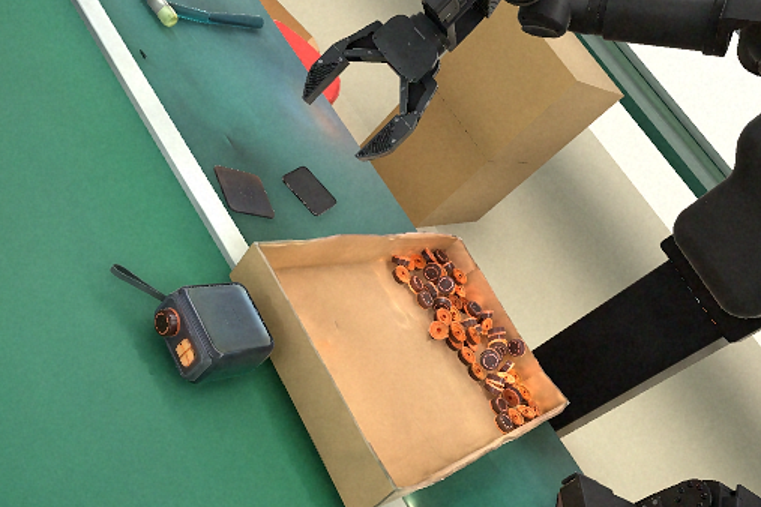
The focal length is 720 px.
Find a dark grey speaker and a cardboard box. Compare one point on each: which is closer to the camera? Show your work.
Dark grey speaker: at (228, 326), depth ~ 68.8 cm
Cardboard box: at (425, 411), depth ~ 88.5 cm
Compare the depths: 68.8 < 88.5
Answer: dark grey speaker
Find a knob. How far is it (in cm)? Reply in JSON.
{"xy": [436, 275], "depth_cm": 106.3}
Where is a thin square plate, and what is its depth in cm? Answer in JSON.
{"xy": [236, 186], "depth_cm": 90.3}
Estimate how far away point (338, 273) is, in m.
0.938
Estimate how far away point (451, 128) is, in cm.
267.8
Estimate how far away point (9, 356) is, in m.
0.585
